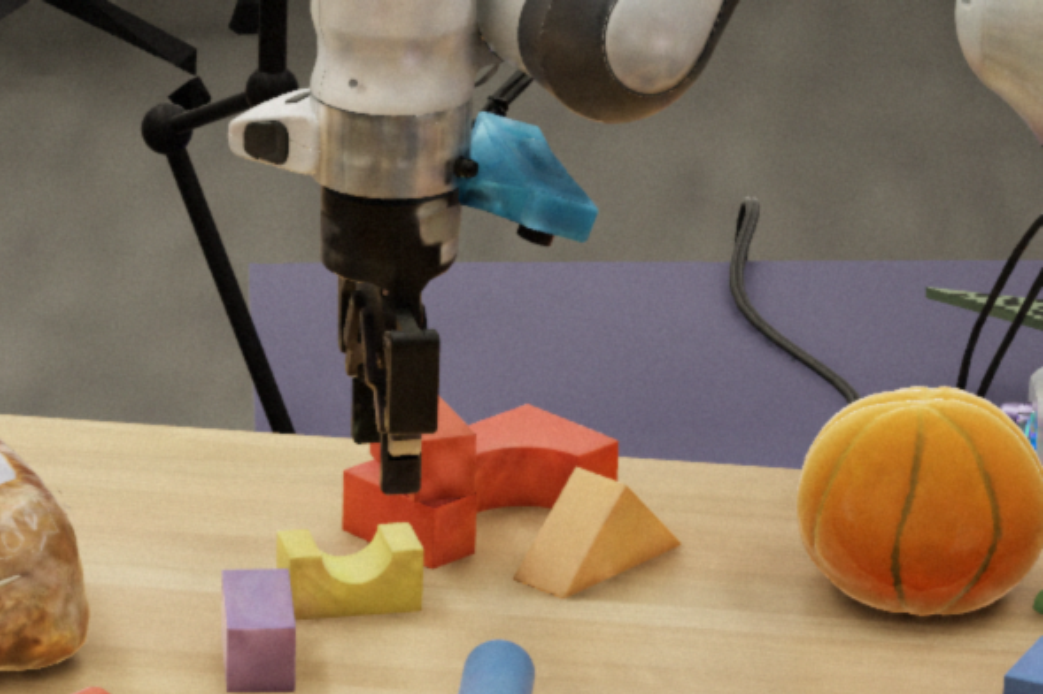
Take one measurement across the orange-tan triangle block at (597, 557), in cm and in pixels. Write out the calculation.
Actual span ≈ 6.5 cm
Opposite edges: (578, 592), (634, 494)
Span in the image = √((634 − 578)² + (592 − 494)²) = 113 px
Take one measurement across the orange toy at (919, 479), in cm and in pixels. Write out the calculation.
Actual span ≈ 13.3 cm
Opposite edges: (919, 385), (919, 615)
Span in the image = 615 − 385 = 230 px
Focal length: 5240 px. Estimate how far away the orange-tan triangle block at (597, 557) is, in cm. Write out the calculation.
Depth = focal length × actual span / span in the image = 5240 × 6.5 / 113 = 301.4 cm
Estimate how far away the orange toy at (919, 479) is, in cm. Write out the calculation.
Depth = focal length × actual span / span in the image = 5240 × 13.3 / 230 = 303.0 cm
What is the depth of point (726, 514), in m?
3.019
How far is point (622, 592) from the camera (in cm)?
291.6
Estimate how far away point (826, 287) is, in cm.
367.5
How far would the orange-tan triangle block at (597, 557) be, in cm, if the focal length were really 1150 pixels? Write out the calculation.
Depth = focal length × actual span / span in the image = 1150 × 6.5 / 113 = 66.2 cm
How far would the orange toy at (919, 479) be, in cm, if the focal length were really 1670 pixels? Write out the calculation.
Depth = focal length × actual span / span in the image = 1670 × 13.3 / 230 = 96.6 cm
